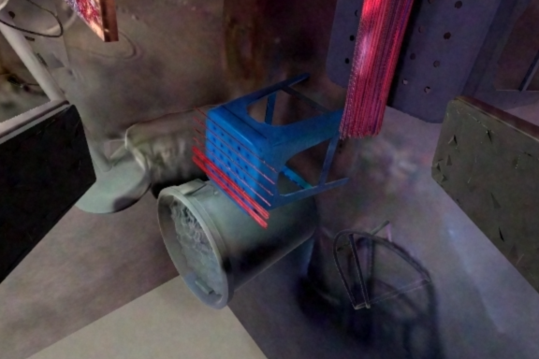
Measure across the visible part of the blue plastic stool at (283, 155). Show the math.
True span ≈ 39.8 cm
Endpoints: (258, 89), (300, 199)
Span in pixels = √((300 − 258)² + (199 − 89)²) = 118 px
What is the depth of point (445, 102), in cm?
54.6
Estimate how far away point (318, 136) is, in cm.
104.2
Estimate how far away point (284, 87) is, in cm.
119.9
